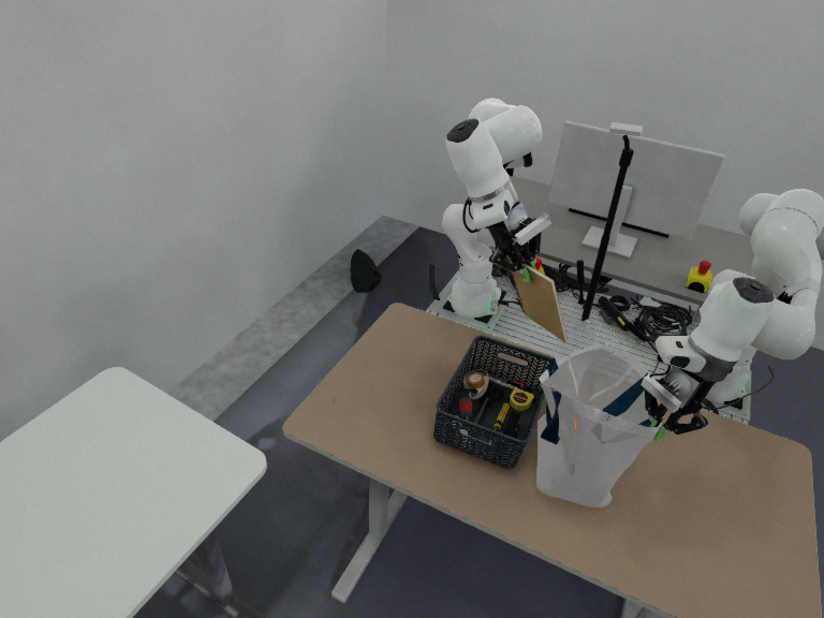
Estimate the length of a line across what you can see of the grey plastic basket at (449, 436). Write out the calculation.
Real size ≈ 31.5 cm
Edges: (472, 455), (508, 343)
Size in pixels = sqrt((508 - 472)^2 + (455 - 343)^2) = 118 px
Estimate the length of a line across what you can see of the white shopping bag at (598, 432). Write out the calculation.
Real size ≈ 36.8 cm
Edges: (597, 507), (601, 343)
Size in pixels = sqrt((601 - 597)^2 + (507 - 343)^2) = 164 px
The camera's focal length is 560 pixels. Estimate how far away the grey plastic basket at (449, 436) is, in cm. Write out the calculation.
Depth = focal length * real size / size in pixels = 560 * 31.5 / 118 = 149.5 cm
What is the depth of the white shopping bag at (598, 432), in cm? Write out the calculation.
Depth = focal length * real size / size in pixels = 560 * 36.8 / 164 = 125.7 cm
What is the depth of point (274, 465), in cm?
236.6
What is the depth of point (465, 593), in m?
1.987
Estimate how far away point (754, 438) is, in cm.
144.8
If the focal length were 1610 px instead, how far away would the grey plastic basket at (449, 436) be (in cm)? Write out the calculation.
Depth = focal length * real size / size in pixels = 1610 * 31.5 / 118 = 429.8 cm
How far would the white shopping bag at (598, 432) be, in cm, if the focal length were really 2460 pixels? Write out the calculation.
Depth = focal length * real size / size in pixels = 2460 * 36.8 / 164 = 552.0 cm
